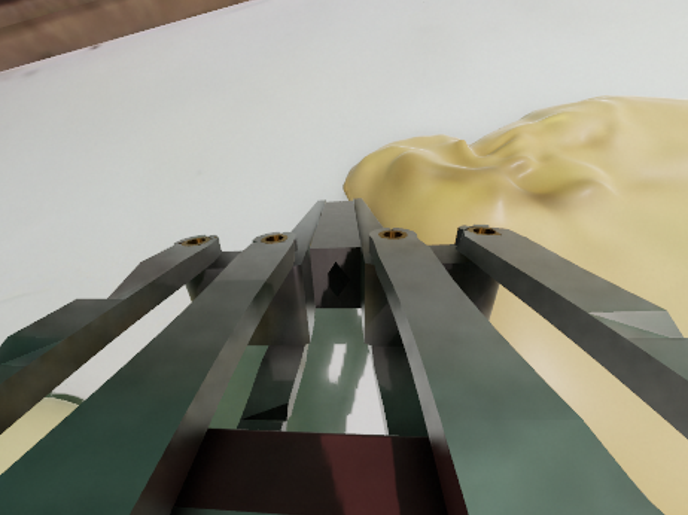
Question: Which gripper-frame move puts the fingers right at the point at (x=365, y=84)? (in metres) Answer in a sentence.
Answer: The gripper-frame move from the fingertips to the point at (x=365, y=84) is 0.016 m right, 0.080 m up and 0.124 m forward.

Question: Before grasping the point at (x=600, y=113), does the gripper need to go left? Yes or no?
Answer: no

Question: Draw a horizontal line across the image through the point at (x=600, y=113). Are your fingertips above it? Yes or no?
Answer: No.

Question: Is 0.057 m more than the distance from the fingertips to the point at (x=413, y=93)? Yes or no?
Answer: no

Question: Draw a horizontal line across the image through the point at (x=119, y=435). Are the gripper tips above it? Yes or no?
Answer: Yes.

